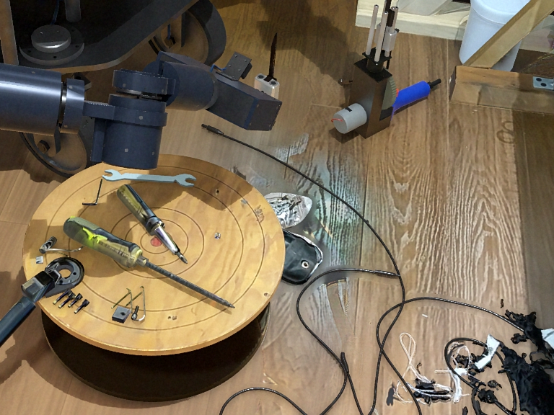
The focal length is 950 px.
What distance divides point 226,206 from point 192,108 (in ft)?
0.726

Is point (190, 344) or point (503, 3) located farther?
point (503, 3)

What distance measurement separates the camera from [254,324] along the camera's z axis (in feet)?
4.572

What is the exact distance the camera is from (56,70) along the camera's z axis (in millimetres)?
1365

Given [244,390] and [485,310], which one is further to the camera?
[485,310]

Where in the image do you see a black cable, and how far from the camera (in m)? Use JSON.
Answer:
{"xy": [297, 302], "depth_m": 1.437}

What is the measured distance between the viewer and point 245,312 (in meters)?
1.233

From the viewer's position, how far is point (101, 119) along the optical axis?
3.542ft

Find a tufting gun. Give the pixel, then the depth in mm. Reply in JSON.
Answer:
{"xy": [376, 112], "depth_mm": 1676}

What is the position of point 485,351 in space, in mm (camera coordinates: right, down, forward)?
(308, 213, 1402)

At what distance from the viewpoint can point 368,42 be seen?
5.233 ft

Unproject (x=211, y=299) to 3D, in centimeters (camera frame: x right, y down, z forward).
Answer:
(-8.4, 11.9, 122.7)

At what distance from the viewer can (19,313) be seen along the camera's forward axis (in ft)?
3.928

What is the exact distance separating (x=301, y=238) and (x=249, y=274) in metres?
0.256

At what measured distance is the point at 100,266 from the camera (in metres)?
1.266

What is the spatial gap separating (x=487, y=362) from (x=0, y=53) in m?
0.836

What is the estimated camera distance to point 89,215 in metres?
1.328

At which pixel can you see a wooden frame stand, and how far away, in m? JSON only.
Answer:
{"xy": [524, 86], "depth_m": 1.771}

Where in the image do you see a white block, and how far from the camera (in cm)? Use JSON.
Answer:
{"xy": [267, 85], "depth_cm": 136.6}

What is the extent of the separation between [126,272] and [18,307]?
0.483 feet

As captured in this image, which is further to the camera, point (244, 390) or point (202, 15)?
point (202, 15)
